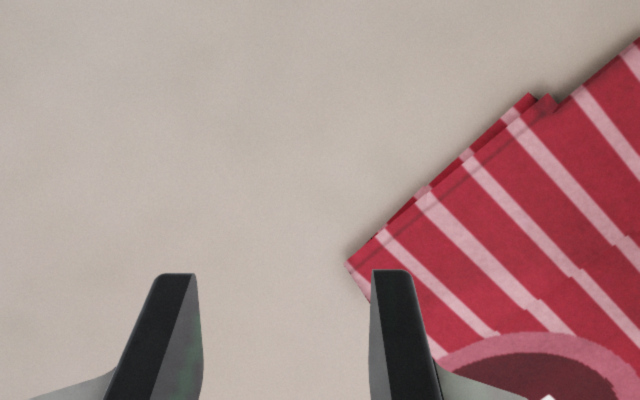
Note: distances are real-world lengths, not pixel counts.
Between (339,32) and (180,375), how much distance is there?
0.221 metres

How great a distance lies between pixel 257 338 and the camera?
361 millimetres

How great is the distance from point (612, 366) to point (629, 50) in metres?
0.170

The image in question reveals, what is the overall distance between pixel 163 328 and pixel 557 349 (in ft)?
1.001

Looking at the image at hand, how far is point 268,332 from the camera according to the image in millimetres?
359

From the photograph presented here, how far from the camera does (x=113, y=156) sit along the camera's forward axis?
319mm

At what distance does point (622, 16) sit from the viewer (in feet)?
0.949

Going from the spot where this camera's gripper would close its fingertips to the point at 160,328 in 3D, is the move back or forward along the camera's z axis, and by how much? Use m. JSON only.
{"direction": "back", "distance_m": 0.020}

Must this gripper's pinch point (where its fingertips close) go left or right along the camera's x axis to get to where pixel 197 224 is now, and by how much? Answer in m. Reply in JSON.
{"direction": "left", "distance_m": 0.055}

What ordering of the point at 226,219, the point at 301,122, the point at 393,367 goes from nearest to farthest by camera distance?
the point at 393,367, the point at 301,122, the point at 226,219

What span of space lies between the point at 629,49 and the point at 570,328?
144 millimetres

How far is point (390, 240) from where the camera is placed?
12.79 inches

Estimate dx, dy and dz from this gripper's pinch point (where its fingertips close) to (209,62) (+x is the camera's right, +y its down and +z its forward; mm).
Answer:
(-43, -81, 187)

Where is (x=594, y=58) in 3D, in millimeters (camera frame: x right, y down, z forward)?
(121, -62, 297)

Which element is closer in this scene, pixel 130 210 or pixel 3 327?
pixel 130 210

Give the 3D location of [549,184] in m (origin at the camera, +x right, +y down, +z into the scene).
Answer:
(0.106, -0.007, 0.312)

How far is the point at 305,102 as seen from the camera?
0.307m

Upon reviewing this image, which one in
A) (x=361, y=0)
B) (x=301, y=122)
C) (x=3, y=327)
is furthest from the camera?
(x=3, y=327)

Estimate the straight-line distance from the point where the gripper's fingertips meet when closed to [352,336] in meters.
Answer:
0.253

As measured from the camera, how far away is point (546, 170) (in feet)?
1.013

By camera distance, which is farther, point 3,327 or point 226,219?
point 3,327

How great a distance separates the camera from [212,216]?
0.331 meters

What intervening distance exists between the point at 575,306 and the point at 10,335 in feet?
0.977

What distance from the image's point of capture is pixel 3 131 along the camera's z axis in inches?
12.40

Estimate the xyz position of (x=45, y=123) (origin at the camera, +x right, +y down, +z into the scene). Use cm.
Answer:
(-12.8, -3.6, 31.3)

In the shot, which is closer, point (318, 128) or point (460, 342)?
point (318, 128)

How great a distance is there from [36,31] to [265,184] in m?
0.122
